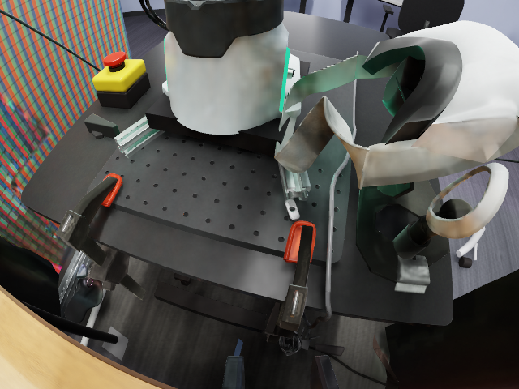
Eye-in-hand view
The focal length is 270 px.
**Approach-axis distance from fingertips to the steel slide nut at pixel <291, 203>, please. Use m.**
Approximately 0.189 metres

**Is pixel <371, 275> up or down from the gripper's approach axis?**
Down

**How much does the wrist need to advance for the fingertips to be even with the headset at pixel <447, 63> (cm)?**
Approximately 5.9 centimetres

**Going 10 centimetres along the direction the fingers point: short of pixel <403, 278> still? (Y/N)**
Y

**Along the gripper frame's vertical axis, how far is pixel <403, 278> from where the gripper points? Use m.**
0.046 metres down

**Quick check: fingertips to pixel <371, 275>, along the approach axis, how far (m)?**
Approximately 0.145 metres

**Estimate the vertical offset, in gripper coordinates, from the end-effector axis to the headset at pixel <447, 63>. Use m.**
0.152 metres up

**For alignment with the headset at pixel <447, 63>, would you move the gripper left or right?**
Right

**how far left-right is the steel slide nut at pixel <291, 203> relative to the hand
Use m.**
0.026 metres to the right

